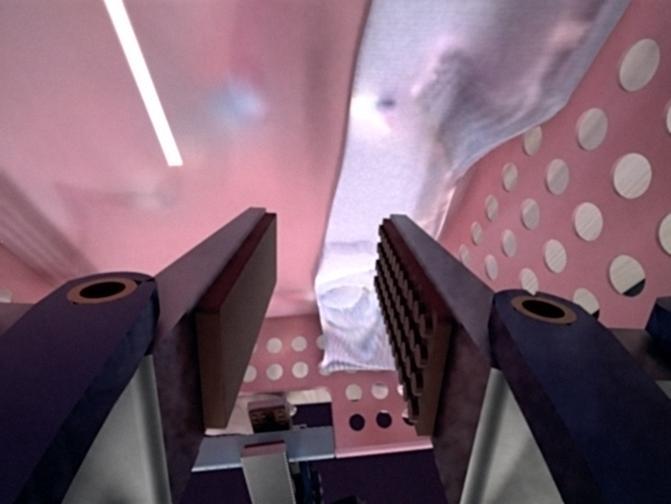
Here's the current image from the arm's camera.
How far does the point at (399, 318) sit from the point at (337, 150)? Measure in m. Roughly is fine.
0.08 meters or so.

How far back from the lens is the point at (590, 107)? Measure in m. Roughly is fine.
The point at (590, 107) sits about 0.08 meters away.

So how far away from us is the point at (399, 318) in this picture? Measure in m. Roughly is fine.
0.07 meters, roughly.

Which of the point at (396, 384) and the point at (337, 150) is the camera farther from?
The more distant is the point at (396, 384).

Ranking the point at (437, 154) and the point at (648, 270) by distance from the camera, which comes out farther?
The point at (437, 154) sits farther back.

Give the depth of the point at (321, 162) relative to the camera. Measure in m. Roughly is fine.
Around 0.13 meters.

